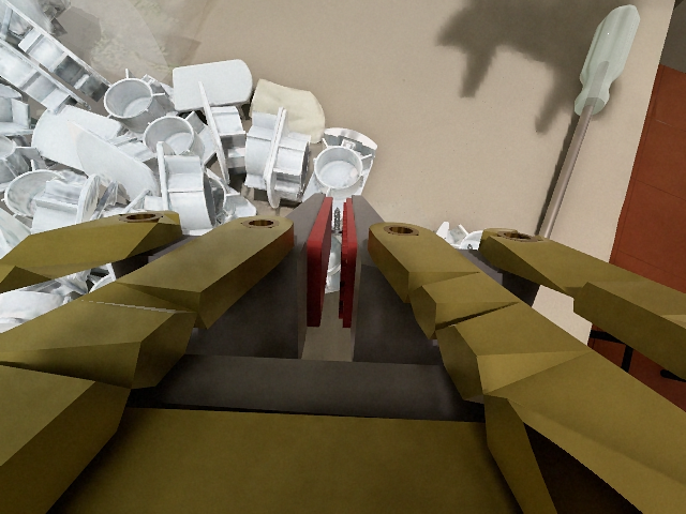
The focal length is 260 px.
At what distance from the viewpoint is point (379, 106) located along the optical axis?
6.29 inches

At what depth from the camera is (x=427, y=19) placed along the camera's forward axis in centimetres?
17.7

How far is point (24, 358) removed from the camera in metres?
0.016

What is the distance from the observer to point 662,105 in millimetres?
1165

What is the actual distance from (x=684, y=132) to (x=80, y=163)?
1.955 meters

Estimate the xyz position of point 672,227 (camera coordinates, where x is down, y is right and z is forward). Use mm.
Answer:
(-116, 1294, 1031)

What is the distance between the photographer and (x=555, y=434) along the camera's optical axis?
0.042ft

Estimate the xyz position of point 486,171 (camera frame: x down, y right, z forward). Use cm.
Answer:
(-4.9, 8.2, 15.1)

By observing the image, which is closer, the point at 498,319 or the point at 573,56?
the point at 498,319

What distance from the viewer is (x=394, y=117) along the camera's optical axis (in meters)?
0.158

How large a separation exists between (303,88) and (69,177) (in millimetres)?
137

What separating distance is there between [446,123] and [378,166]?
5.1cm

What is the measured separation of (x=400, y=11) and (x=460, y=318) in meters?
0.233

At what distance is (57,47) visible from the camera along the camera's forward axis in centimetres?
12.5

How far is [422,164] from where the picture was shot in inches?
5.96

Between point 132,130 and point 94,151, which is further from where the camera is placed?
point 132,130

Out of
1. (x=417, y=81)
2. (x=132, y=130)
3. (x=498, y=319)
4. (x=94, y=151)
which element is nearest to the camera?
(x=498, y=319)

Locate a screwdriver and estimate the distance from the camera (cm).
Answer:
(619, 20), 15.5 cm
